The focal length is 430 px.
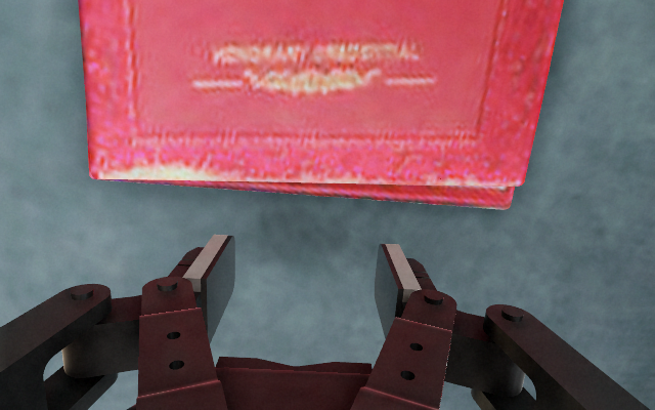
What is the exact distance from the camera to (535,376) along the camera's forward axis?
8.8 centimetres

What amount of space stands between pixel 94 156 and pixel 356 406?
0.435ft

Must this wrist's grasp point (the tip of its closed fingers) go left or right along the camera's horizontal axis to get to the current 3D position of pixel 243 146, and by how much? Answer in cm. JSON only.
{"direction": "left", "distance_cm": 2.2}

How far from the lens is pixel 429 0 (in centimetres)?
13.9

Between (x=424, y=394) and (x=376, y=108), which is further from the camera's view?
(x=376, y=108)

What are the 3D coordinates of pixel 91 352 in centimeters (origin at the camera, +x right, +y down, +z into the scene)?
(-5.6, 3.5, 10.1)

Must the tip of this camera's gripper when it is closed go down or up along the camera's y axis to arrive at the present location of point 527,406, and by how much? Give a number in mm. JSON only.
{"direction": "down", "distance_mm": 26}

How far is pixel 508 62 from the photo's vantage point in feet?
0.474

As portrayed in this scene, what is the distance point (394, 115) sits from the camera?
14.9cm

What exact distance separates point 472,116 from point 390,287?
6.8cm

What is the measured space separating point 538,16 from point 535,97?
1.03 inches

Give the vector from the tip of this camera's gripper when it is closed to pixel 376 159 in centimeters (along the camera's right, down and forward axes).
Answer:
(2.5, -3.9, 0.1)

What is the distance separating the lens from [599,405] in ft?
0.252

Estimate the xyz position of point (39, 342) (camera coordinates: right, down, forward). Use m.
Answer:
(-0.057, 0.027, 0.084)

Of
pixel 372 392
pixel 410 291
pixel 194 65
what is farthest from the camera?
pixel 194 65

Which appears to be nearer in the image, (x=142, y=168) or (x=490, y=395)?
(x=490, y=395)

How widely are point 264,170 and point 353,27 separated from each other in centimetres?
5.7

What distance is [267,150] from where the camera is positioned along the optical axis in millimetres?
152

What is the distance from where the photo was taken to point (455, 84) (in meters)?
0.146

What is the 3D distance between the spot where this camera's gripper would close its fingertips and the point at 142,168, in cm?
6.8

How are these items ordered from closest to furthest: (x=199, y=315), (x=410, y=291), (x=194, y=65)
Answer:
(x=199, y=315), (x=410, y=291), (x=194, y=65)

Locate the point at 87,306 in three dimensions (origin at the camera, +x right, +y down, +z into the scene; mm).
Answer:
(-55, 23, 97)

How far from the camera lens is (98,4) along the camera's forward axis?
13.7cm

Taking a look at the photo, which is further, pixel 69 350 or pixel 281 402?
pixel 69 350

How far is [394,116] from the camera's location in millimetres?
149

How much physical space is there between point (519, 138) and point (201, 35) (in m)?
0.115

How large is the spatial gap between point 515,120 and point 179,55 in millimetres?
118
